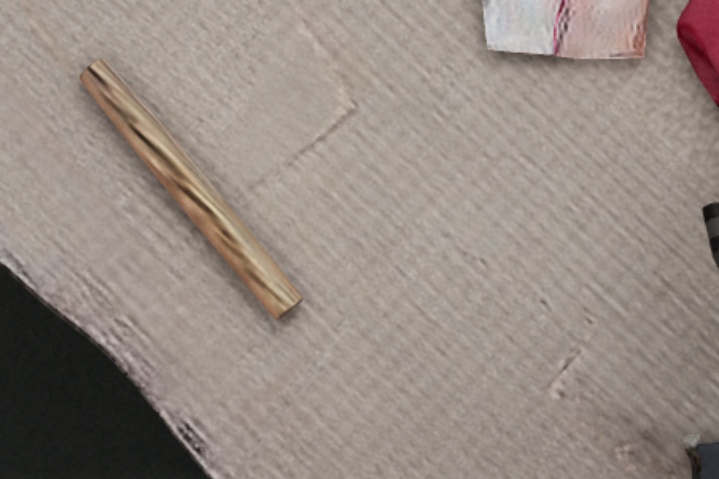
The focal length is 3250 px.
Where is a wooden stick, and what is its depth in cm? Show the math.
Pixel: (96, 78)
Opposite edges: (89, 66), (292, 310)
Size in pixels = sqrt((292 - 89)^2 + (310 - 66)^2) = 317 px
Physical size: about 17.1 cm
Distance = focal length * physical size / size in pixels = 3250 * 17.1 / 317 = 175.3 cm
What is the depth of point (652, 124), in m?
1.765
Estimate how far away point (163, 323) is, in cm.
174.8
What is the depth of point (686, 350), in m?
1.743
